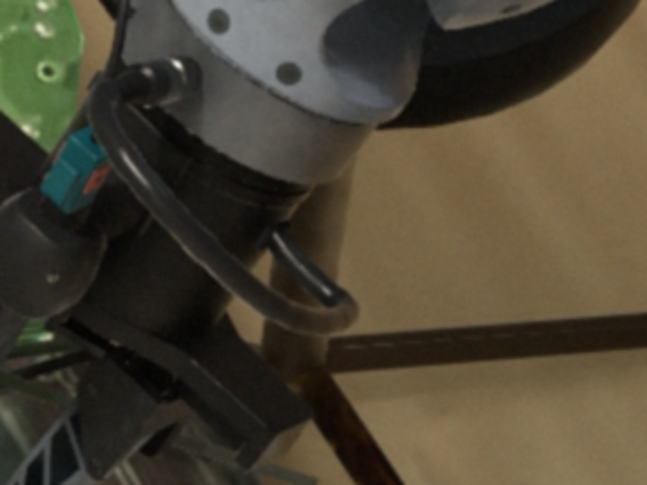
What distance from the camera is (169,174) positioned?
31.99 inches

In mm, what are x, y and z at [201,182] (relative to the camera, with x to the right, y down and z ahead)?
(-33, -16, 817)

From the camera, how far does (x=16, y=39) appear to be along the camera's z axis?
1.018 m

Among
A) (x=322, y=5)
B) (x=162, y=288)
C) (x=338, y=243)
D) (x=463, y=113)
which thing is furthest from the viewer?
(x=338, y=243)

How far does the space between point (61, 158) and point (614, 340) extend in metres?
1.290

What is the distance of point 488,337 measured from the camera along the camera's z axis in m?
2.006

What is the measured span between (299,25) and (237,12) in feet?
0.057

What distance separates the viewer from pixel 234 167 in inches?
32.08

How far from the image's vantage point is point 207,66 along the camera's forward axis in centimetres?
80.0

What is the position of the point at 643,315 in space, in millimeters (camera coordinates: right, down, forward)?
(217, 49, 2051)

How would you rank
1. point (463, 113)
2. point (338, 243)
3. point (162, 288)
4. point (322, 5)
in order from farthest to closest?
point (338, 243) → point (463, 113) → point (162, 288) → point (322, 5)

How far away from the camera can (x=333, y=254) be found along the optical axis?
1.864 meters

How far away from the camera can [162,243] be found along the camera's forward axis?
32.48 inches

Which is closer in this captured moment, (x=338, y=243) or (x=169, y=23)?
(x=169, y=23)

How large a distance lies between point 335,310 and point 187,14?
0.289 ft

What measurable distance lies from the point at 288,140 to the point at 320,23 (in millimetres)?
39

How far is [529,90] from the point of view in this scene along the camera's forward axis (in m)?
1.564

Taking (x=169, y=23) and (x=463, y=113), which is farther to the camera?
(x=463, y=113)

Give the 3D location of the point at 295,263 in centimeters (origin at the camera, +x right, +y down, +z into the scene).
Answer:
(-0.8, 0.6, 83.5)

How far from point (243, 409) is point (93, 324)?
48mm

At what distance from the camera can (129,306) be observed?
2.734 ft

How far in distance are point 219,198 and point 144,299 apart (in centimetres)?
3.7

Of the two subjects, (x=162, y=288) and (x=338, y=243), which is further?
(x=338, y=243)
